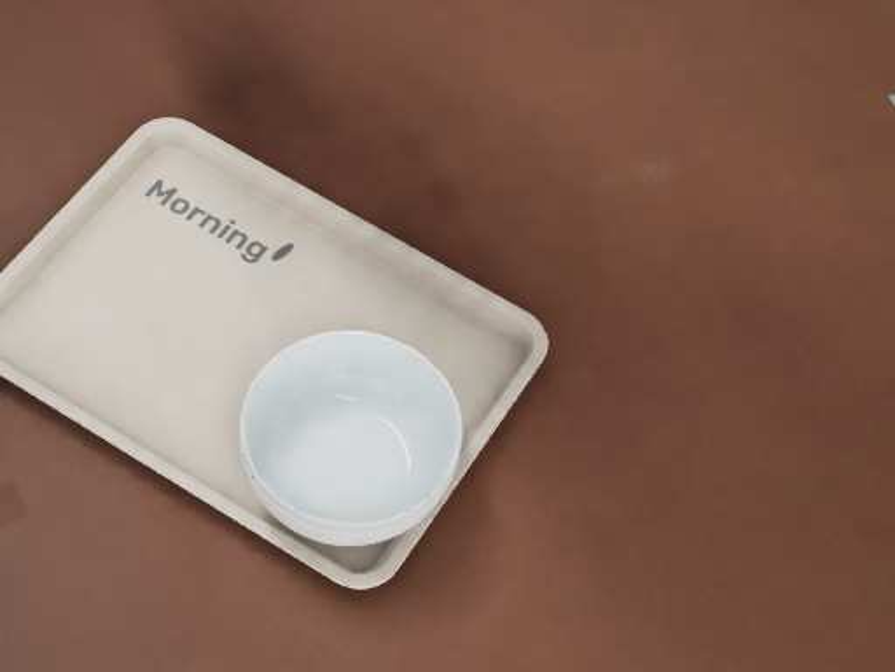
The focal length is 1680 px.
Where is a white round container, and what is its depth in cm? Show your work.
Pixel: (336, 469)
Edges: (239, 438), (461, 438)
Size in pixels = 461 - 239 = 222 px
True size ≈ 12.1 cm
Distance from the camera = focal length * true size / size in pixels = 1680 * 12.1 / 222 = 91.6 cm
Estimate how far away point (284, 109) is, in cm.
110.3
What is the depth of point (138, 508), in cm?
94.3
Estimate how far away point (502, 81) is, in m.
1.133
